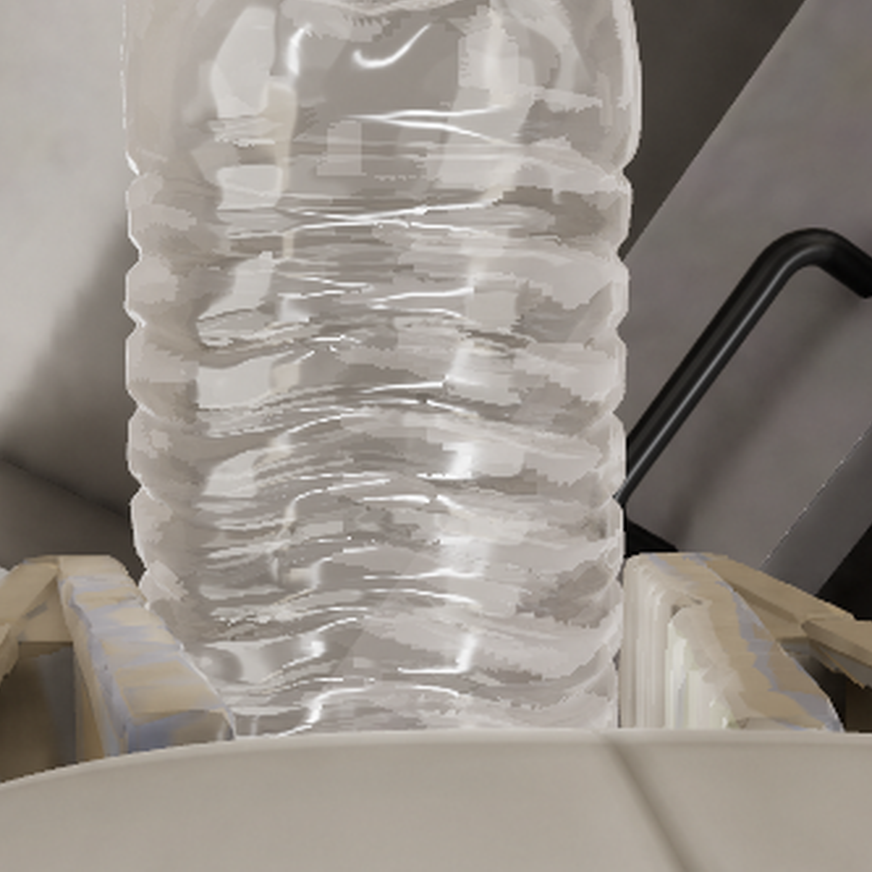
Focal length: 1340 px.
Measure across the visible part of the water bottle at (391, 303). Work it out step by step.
Real size ≈ 5.7 cm
Opposite edges: (126, 308), (628, 299)
Apparent size = √((628 − 126)² + (308 − 299)²) = 502 px
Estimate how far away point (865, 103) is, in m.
0.358
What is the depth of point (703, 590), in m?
0.128
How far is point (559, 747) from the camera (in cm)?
5.3
